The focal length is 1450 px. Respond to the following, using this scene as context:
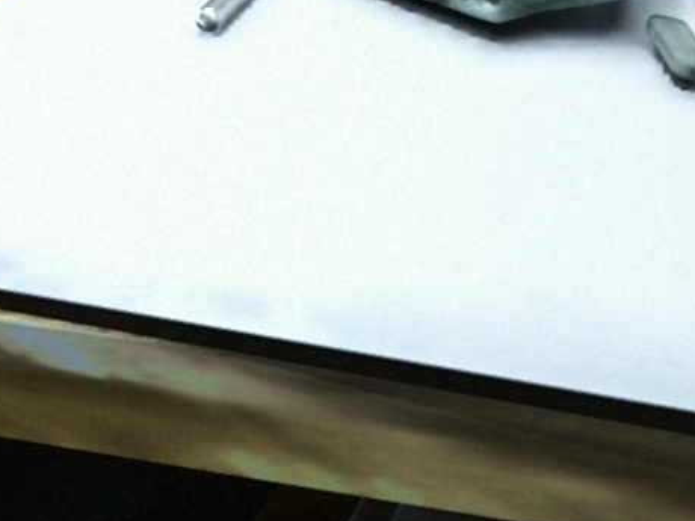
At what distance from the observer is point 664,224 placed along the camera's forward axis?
346 millimetres

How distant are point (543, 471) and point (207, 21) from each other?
178 mm

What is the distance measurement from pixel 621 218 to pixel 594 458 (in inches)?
2.52

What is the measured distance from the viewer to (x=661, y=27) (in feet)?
1.341

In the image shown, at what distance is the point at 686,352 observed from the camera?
307mm

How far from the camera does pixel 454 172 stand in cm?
36.3

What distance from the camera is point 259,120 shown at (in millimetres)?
384

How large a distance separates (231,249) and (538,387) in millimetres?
79

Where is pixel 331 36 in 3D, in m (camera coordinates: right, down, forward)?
(-0.005, -0.066, 0.425)

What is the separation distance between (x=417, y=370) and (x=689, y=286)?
0.218 feet

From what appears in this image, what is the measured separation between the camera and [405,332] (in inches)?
12.19

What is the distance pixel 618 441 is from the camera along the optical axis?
308 millimetres

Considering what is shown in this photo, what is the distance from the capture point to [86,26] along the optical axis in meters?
0.430

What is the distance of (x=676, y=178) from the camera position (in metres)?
0.363

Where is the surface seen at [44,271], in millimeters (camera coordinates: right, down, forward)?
(-69, 3, 325)

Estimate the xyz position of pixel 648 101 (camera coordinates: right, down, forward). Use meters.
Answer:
(0.080, -0.043, 0.395)
